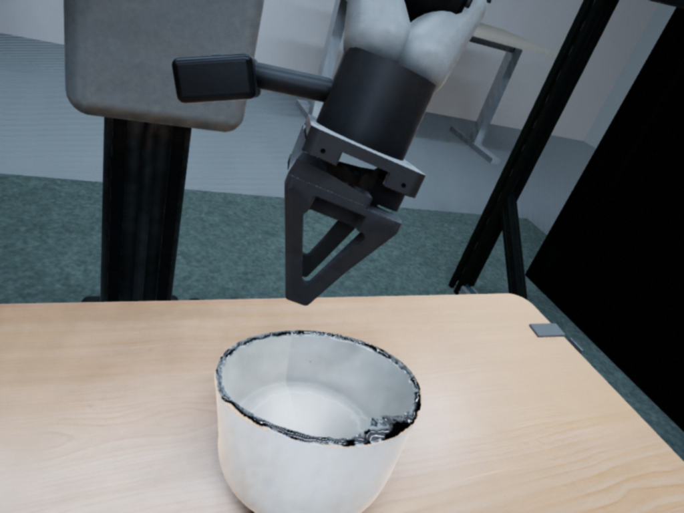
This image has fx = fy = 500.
Along the optical axis, the point at (495, 248) is offset behind the white bowl at (345, 430) by 1.816 meters.
Along the optical axis, the point at (453, 493) is offset behind the point at (287, 448) by 0.099 meters.
Along the optical axis, the point at (198, 186) is offset behind the point at (60, 243) by 0.514 meters.
